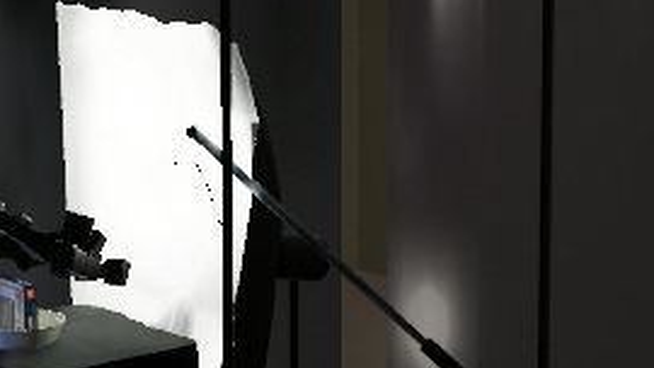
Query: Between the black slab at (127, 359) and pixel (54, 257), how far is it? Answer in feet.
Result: 1.1 feet
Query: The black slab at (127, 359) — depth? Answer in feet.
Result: 14.2 feet
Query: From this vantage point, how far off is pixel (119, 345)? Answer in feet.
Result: 14.6 feet
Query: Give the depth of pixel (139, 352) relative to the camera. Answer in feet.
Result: 14.4 feet
